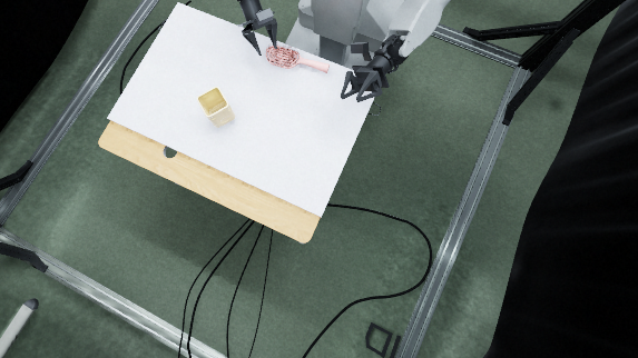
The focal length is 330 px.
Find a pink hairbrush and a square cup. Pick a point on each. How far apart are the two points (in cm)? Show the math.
Pink hairbrush: at (286, 53), depth ≈ 112.5 cm
Square cup: at (218, 103), depth ≈ 109.7 cm
Offset in the image plane ≈ 28.9 cm
Depth offset = 112.5 - 109.7 = 2.8 cm
Total distance = √(offset in the image plane² + depth offset²) = √(28.9² + 2.8²) = 29.0 cm
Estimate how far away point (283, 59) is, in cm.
113.5
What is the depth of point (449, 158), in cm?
166.8
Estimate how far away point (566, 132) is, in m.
1.671
